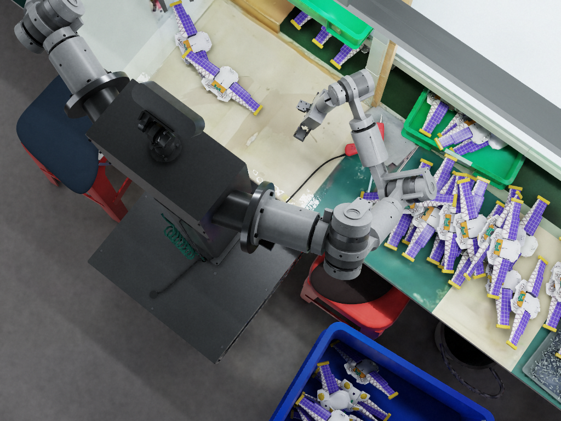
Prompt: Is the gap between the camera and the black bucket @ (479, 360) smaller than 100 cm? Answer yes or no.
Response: no

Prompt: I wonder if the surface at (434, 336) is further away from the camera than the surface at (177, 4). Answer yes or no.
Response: yes

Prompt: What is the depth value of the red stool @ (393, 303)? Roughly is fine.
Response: 252 cm

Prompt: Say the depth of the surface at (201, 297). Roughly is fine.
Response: 261 cm

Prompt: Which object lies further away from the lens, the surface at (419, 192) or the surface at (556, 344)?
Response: the surface at (556, 344)

